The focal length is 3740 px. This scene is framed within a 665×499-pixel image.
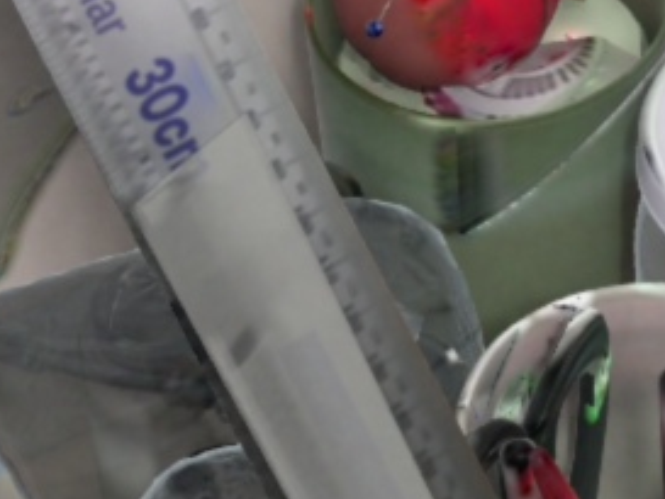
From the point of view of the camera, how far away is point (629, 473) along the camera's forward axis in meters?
0.80

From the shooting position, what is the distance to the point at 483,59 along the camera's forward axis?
0.79 m

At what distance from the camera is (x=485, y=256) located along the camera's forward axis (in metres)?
0.81

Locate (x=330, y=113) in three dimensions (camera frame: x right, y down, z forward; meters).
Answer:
(-0.001, -0.029, 0.805)

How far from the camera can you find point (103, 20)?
2.132ft

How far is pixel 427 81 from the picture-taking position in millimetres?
791

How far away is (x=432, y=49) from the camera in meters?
0.78

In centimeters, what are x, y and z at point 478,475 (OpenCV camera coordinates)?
(2.6, 4.1, 67.3)

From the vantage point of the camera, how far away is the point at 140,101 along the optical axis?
65.3 centimetres

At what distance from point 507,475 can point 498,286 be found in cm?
10.9

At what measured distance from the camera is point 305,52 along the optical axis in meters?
0.87

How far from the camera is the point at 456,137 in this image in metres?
0.78

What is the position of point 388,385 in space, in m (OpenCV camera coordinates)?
(0.010, 0.024, 0.668)
